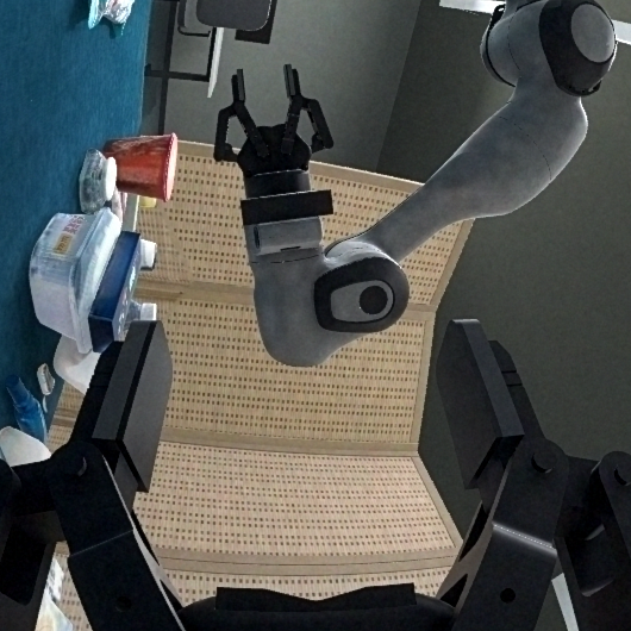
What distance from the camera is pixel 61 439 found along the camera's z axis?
129.1 cm

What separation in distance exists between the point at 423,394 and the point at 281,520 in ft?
2.205

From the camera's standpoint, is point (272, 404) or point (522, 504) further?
point (272, 404)

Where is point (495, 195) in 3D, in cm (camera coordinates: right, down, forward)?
(21.0, -13.5, 50.9)

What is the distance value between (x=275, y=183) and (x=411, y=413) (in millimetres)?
1285

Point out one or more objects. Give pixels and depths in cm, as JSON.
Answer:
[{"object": "white tub", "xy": [52, 272], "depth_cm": 45.9}, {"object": "dark blue box", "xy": [123, 280], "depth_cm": 53.3}]

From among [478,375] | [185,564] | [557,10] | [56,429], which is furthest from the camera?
[56,429]

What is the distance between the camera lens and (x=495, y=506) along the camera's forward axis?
76 mm

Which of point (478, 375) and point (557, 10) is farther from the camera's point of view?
point (557, 10)

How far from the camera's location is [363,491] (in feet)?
4.580

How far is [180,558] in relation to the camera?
40.33 inches

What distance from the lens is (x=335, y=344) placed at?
54.5 centimetres

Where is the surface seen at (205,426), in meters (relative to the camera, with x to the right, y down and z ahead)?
(-0.350, 0.361, 1.469)

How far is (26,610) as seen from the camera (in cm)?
6.9

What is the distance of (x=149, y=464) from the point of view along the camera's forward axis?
10.0 centimetres

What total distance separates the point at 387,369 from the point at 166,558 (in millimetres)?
924

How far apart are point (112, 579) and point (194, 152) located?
1.229m

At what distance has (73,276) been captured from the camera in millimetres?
450
